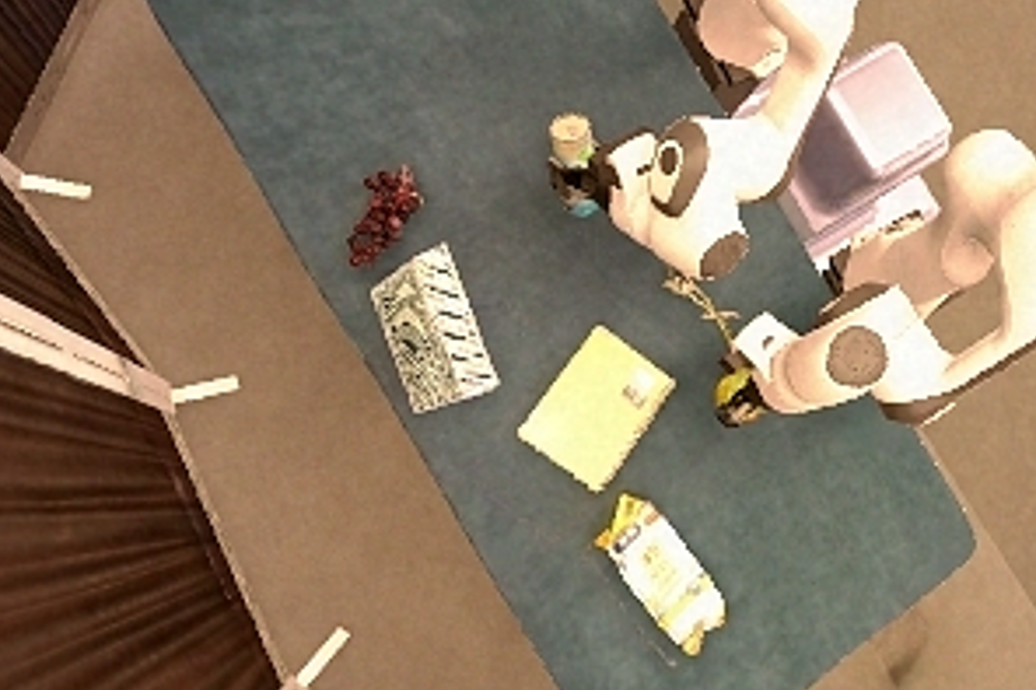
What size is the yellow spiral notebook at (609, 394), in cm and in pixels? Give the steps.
True size ≈ 20.9 cm
Edges: (557, 465), (639, 354)
Size in the image = √((639 - 557)² + (465 - 354)²) = 138 px
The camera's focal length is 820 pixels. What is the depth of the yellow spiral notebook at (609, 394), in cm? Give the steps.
Distance = focal length · true size / size in the image = 820 · 20.9 / 138 = 124.2 cm
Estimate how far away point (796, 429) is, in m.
1.306
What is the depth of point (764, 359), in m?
1.012
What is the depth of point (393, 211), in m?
1.166
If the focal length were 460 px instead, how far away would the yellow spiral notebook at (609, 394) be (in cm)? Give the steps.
Distance = focal length · true size / size in the image = 460 · 20.9 / 138 = 69.7 cm
